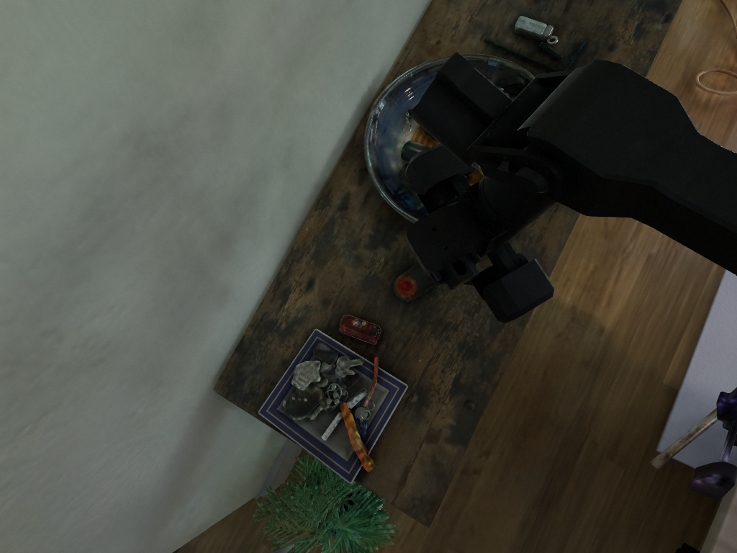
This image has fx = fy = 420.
From the camera, how far is the potted pine at (327, 489)?
Answer: Approximately 31.8 inches.
Guess how far the pale grey-green block at (537, 33) is from the lens.
Answer: Approximately 25.3 inches.
the depth at the spot at pixel (304, 307)?
Answer: Approximately 24.2 inches.
In the actual world, the pale grey-green block at (537, 33) is how far from the hex key at (529, 58)?
Answer: Approximately 1.5 inches.
The hex key at (529, 58) — depth?
Answer: Approximately 25.4 inches.
